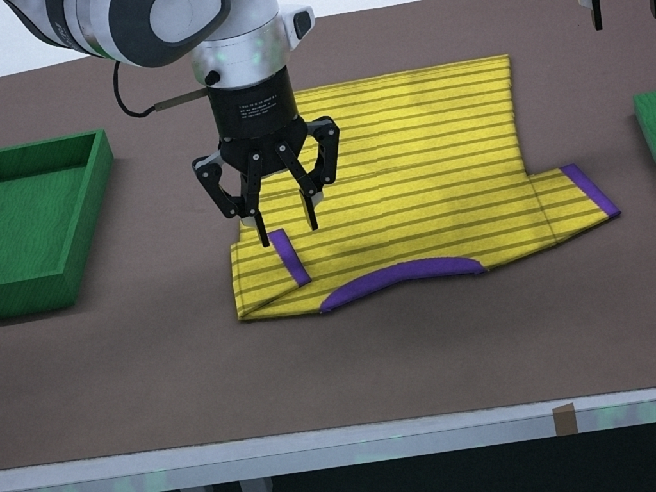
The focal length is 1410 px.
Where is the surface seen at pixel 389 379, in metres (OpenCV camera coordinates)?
(0.051, 0.112, 1.180)

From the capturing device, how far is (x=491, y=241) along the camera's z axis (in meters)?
1.31

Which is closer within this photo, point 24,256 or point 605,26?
point 24,256

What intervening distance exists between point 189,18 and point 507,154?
17.00 inches

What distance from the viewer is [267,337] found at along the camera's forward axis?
4.157 ft

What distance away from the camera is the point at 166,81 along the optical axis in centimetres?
177.0

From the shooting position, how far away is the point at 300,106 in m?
1.62

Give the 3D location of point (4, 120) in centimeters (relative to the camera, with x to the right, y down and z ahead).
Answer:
(-40.9, -15.9, 177.8)

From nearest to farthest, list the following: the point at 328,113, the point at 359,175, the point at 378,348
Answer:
the point at 378,348
the point at 359,175
the point at 328,113

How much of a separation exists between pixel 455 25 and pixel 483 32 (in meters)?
0.04

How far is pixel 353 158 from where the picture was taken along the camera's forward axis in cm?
149.4

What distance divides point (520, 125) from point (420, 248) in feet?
0.79

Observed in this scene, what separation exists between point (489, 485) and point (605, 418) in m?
1.04

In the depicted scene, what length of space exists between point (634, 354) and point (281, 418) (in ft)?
0.96

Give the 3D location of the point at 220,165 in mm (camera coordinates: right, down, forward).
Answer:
(-98, -74, 1286)

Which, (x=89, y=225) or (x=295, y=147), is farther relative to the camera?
(x=89, y=225)

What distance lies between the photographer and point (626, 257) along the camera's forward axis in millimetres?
1252

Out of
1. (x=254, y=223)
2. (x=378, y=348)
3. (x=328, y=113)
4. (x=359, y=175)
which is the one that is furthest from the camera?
(x=328, y=113)

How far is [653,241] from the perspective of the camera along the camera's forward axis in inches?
49.73

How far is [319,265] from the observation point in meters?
1.34

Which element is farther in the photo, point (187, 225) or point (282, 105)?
point (187, 225)

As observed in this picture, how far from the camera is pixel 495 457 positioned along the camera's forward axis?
7.132 ft

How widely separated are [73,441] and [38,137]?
0.61 meters
